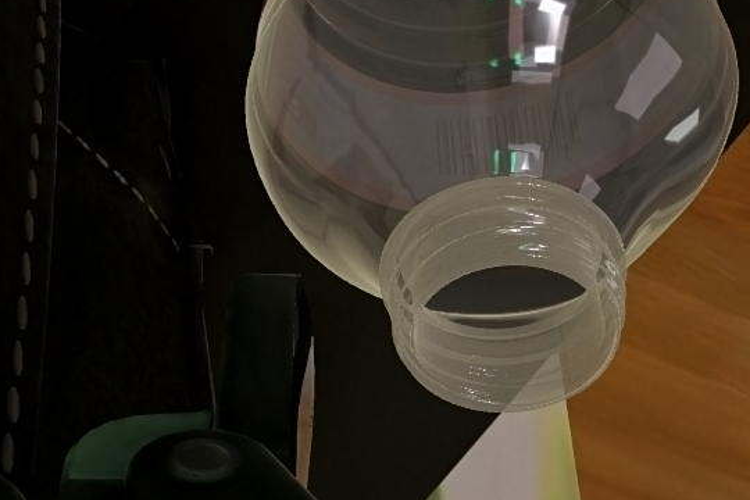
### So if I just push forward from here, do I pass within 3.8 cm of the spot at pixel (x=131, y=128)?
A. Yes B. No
B

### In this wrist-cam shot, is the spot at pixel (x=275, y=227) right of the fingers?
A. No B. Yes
A

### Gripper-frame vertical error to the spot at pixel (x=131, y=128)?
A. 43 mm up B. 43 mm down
B

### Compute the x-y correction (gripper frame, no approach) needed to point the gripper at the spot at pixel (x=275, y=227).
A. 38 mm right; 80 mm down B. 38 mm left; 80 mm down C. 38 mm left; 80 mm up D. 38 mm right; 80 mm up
B

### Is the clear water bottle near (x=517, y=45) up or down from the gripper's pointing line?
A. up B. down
A

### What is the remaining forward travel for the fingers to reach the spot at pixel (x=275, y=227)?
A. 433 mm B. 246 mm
B

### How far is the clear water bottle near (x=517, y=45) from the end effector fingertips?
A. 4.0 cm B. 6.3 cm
A

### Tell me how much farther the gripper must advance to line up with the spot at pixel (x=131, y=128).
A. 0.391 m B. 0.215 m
B

